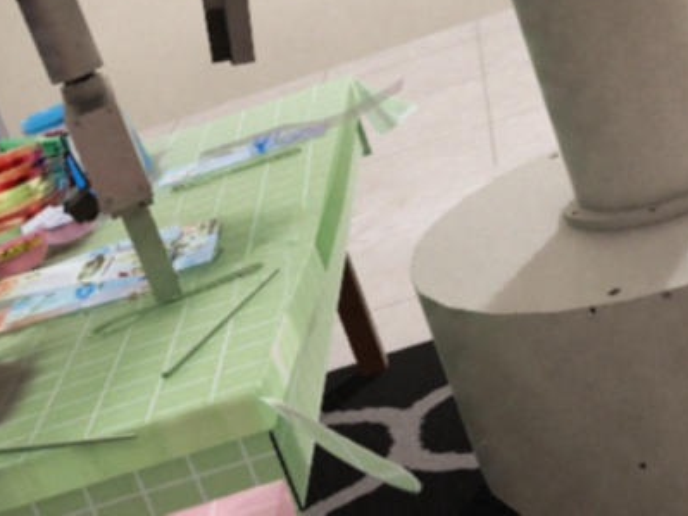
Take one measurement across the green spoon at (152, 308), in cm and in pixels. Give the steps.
Physical span ≈ 16.4 cm
Endpoints: (86, 337), (260, 262)
Span in pixels = √((260 - 86)² + (337 - 262)²) = 189 px
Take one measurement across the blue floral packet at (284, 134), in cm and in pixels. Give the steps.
Physical span ≈ 29.7 cm
Endpoints: (162, 179), (398, 92)
Span in pixels = √((398 - 162)² + (179 - 92)²) = 252 px
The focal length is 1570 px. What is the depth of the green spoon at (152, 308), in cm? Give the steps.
Distance from the camera = focal length × physical span / span in pixels = 1570 × 16.4 / 189 = 136.2 cm
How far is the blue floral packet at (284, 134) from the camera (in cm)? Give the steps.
Distance from the camera = focal length × physical span / span in pixels = 1570 × 29.7 / 252 = 185.0 cm
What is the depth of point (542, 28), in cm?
140.8
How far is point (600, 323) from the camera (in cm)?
129.4
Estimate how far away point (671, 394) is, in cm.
130.0
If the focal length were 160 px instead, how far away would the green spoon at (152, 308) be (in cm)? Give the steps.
Distance from the camera = focal length × physical span / span in pixels = 160 × 16.4 / 189 = 13.9 cm
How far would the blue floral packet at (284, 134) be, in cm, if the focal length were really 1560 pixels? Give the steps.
Distance from the camera = focal length × physical span / span in pixels = 1560 × 29.7 / 252 = 183.9 cm
